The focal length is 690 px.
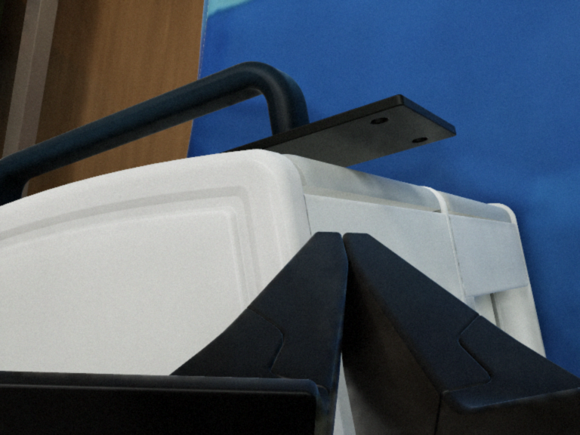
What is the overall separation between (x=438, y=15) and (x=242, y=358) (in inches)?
11.73

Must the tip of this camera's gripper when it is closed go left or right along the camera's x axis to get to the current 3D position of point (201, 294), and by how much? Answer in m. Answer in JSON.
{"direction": "left", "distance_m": 0.026}

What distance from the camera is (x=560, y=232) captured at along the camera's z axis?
0.981 ft

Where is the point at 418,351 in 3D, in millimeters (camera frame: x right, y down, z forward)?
(13, 13, 68)

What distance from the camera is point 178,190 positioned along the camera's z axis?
0.494ft

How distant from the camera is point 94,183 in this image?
165 millimetres

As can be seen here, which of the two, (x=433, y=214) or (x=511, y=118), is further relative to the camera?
(x=511, y=118)

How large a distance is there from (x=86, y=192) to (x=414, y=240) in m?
0.090

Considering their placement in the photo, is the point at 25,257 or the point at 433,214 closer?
the point at 25,257

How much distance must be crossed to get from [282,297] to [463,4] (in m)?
0.280

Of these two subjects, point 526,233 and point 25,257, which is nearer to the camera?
point 25,257

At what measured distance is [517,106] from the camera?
311mm

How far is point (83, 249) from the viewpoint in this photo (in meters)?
0.164

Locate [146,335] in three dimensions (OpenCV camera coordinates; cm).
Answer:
(-3.2, 2.6, 15.2)

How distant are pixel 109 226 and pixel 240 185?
38 millimetres

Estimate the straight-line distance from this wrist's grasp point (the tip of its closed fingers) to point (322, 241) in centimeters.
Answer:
1.1

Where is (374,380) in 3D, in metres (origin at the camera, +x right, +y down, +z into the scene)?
(0.010, 0.020, 0.084)

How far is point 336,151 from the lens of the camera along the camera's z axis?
0.184 m

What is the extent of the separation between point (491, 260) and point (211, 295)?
0.146 metres

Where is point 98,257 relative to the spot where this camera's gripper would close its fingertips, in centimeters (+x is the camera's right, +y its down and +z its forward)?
(-5.3, 0.2, 4.8)

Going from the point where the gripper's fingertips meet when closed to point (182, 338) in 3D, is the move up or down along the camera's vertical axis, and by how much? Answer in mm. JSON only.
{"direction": "down", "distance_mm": 18}

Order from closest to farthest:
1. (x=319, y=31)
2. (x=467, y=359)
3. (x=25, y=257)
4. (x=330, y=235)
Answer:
(x=467, y=359) → (x=330, y=235) → (x=25, y=257) → (x=319, y=31)

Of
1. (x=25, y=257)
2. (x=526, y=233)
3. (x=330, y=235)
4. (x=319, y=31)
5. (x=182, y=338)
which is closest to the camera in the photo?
(x=330, y=235)

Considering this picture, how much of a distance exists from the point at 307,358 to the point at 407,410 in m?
0.013

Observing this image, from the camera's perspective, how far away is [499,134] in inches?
12.39

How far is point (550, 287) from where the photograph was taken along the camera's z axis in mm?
300

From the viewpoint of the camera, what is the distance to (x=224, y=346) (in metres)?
0.068
